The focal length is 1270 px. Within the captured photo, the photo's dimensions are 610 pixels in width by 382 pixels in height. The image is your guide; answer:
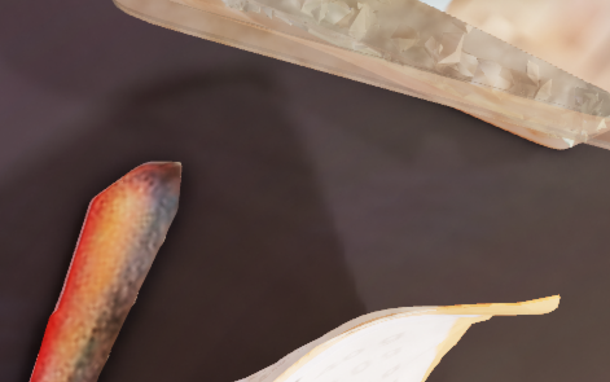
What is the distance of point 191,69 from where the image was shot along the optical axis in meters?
0.449

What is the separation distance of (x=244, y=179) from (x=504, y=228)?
89 millimetres

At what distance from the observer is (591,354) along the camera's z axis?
0.421 metres

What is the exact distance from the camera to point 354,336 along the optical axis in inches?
9.80

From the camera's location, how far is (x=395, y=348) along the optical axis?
0.283 metres

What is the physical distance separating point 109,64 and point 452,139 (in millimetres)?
124

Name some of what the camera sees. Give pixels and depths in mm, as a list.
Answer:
- long tapered strip (117, 237): 425 mm

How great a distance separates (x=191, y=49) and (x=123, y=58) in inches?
0.96

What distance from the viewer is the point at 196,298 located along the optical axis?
42.7 cm

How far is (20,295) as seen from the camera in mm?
427

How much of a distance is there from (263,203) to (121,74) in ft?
0.230

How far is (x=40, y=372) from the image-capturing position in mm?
413

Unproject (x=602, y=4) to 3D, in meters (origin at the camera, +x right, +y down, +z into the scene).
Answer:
(0.089, -0.056, 0.386)

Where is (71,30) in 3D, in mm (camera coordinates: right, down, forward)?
(-84, -58, 453)

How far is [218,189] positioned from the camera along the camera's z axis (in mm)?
437
